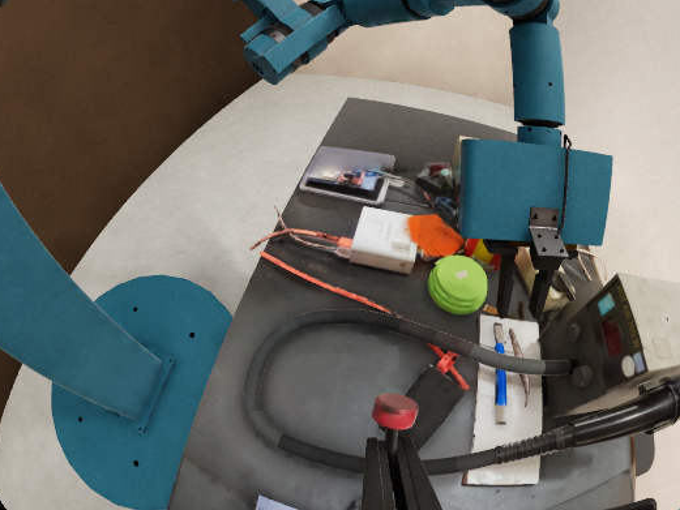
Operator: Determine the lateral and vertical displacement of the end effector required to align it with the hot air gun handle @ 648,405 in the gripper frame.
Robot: Right 225 mm / down 40 mm.
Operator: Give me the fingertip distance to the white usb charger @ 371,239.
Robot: 320 mm.
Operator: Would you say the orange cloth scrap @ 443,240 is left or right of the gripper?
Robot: Right.
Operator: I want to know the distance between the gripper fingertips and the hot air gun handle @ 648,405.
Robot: 231 mm.
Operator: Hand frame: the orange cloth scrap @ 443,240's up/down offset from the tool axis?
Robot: Up 104 mm.
